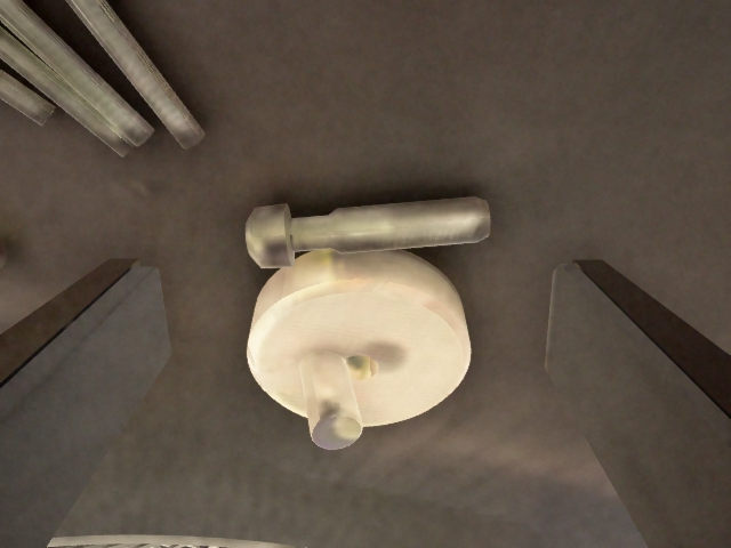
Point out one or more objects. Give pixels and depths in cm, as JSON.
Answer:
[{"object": "cream disc", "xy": [342, 360], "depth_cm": 9.6}, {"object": "thick metal bolt", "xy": [278, 246], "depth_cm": 8.4}, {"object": "long screw", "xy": [114, 109], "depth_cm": 7.6}]

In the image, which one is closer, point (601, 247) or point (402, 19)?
point (402, 19)

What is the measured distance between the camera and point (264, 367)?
9.9 centimetres

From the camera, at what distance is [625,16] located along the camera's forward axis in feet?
0.234

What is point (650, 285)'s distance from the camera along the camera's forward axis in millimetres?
104

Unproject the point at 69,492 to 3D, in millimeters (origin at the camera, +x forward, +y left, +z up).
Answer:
(52, 28, -21)

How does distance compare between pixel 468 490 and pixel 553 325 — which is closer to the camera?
pixel 553 325

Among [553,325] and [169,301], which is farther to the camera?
[169,301]

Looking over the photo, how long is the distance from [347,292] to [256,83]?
3.4 centimetres

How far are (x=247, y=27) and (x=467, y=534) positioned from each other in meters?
0.164

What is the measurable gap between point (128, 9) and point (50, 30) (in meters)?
0.010

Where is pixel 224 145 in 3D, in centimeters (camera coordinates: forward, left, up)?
(8.3, 2.2, 2.0)

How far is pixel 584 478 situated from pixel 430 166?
112 mm

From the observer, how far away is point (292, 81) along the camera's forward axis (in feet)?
0.252

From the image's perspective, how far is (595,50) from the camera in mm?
74

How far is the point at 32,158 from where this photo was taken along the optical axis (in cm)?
8.5

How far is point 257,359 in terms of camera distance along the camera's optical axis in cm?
9.7

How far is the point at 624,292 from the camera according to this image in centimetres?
6.5
